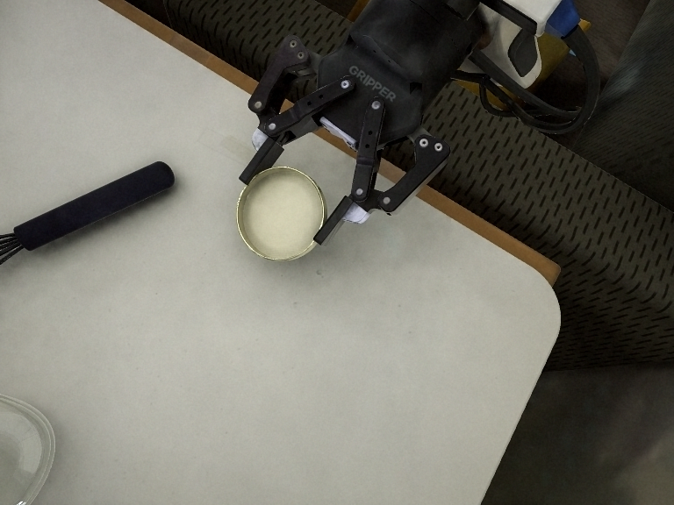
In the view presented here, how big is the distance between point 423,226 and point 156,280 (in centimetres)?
22.7

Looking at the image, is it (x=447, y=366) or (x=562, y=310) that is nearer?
(x=447, y=366)

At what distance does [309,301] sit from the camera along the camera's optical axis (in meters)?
0.364

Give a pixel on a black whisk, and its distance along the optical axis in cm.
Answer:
(142, 178), 35.6 cm

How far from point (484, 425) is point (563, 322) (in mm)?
310

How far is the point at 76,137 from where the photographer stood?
0.387 m

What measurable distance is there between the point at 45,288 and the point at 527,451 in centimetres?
70.7

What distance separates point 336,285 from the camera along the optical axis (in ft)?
1.215

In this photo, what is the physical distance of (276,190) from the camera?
1.063 ft

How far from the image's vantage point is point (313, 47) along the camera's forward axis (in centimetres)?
50.3

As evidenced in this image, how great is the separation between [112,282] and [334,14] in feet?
1.267

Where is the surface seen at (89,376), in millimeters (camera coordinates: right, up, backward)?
(-183, -92, -331)

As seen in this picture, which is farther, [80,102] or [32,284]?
[80,102]

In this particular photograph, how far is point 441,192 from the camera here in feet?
1.662

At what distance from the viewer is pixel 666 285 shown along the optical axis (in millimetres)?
454

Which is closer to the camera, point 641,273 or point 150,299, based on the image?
point 150,299

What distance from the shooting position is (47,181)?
14.69 inches

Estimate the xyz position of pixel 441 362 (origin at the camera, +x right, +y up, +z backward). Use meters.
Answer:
(0.084, -0.088, -0.360)

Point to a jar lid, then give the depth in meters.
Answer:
(268,205), 0.325 meters
